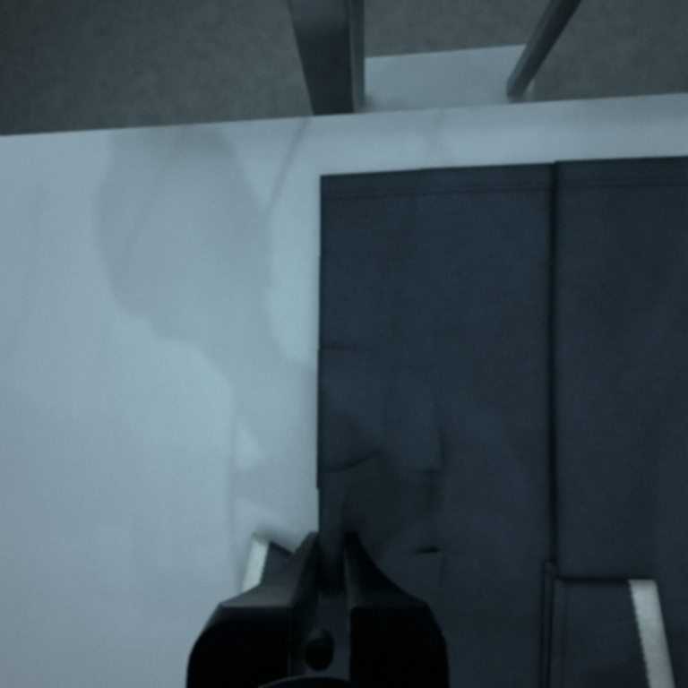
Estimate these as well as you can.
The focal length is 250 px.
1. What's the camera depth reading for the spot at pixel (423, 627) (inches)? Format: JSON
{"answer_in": 2.5}
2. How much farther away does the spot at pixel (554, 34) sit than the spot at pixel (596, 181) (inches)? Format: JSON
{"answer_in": 13.8}
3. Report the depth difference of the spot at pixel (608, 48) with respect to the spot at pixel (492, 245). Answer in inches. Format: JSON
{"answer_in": 26.8}
